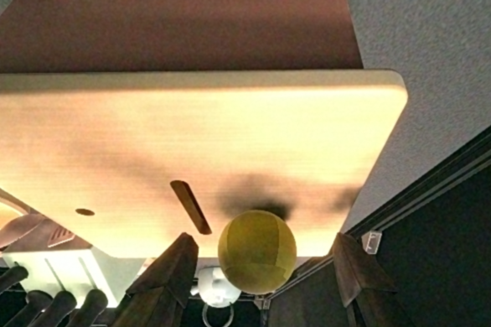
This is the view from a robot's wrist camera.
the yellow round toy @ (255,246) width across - 3.3 cm
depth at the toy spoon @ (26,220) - 22.7 cm
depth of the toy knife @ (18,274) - 22.1 cm
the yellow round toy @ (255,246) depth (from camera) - 11.2 cm
